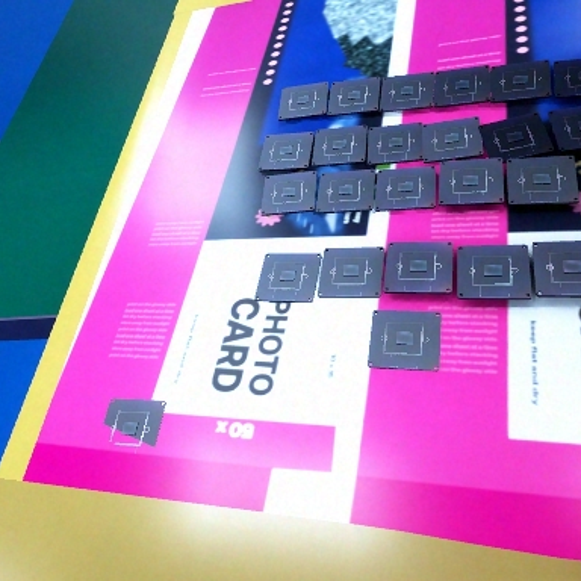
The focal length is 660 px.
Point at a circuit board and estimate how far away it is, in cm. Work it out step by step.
Location: (416, 342)
Opposite edges: (370, 338), (440, 341)
Apparent size = √((440 − 370)² + (341 − 338)²) = 70 px
Actual size ≈ 3.6 cm
Depth = focal length × actual size ÷ apparent size = 660 × 3.6 ÷ 70 = 33.9 cm
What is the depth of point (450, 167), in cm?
42.5
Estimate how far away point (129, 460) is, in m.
0.37
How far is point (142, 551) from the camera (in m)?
0.34
